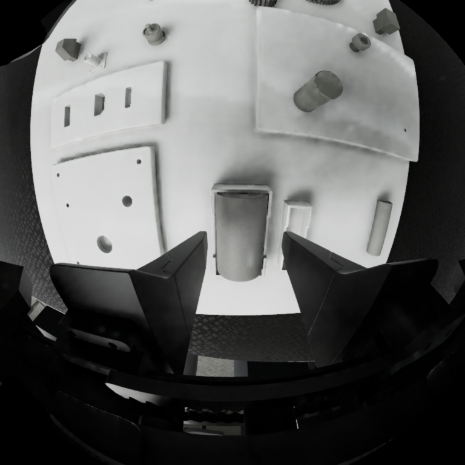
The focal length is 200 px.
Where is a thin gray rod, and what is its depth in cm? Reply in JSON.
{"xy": [381, 232], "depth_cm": 13.8}
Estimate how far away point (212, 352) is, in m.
0.23
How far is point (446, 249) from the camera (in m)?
0.17
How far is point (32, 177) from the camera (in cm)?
13.4
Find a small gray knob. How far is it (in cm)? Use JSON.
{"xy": [154, 39], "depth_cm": 8.5}
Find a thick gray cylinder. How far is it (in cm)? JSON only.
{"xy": [234, 243], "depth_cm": 12.1}
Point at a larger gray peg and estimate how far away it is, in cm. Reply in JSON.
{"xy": [307, 100], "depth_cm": 8.8}
